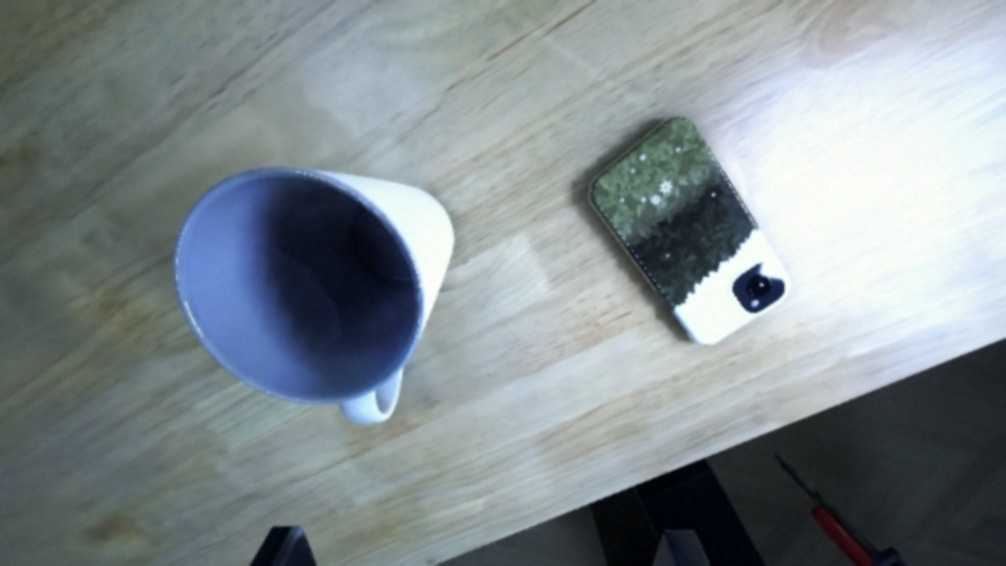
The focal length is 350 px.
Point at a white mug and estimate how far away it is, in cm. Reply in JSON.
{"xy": [310, 313], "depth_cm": 16.9}
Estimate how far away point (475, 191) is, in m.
0.23
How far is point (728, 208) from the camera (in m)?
0.22
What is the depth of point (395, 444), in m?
0.29
